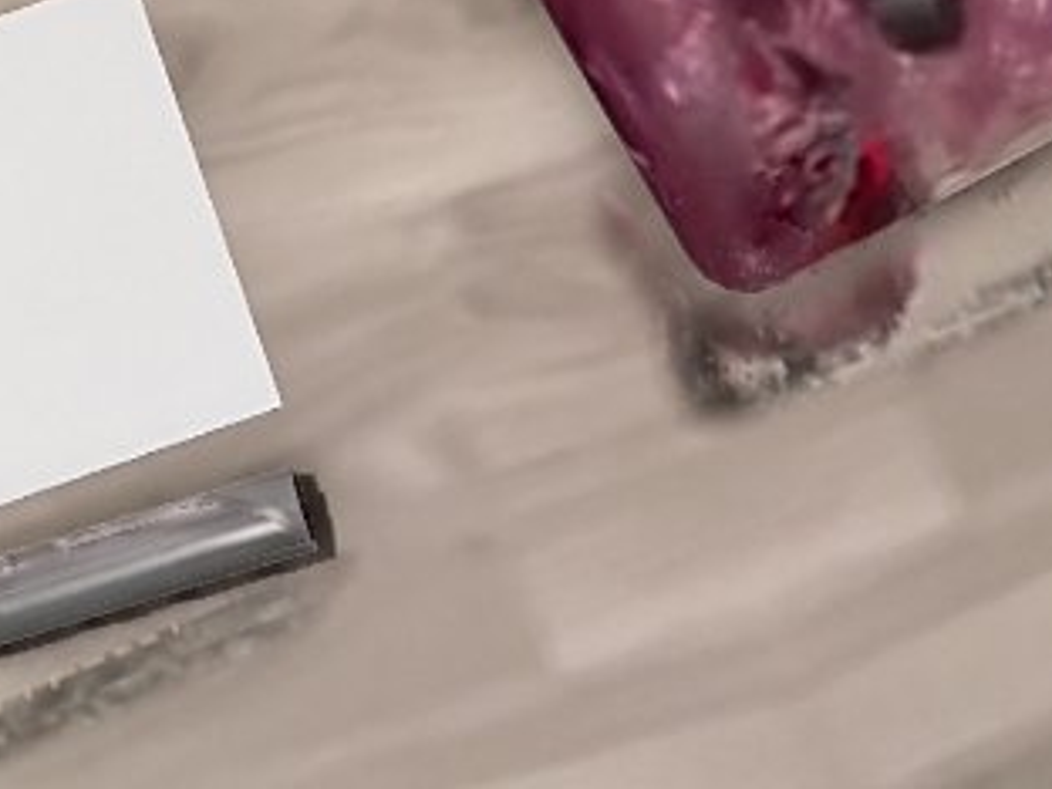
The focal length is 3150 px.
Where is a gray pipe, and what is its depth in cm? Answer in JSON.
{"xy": [92, 588], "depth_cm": 90.3}
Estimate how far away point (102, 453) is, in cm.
93.4
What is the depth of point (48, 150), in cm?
95.6
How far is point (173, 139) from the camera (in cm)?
95.0
